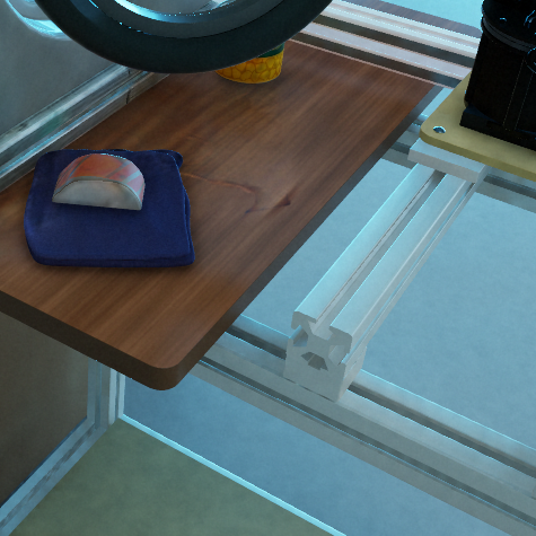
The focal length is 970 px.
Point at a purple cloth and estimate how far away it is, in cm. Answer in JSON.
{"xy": [166, 227], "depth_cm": 68.3}
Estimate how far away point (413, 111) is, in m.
0.861
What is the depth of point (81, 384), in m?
1.466
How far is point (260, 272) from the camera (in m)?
0.663
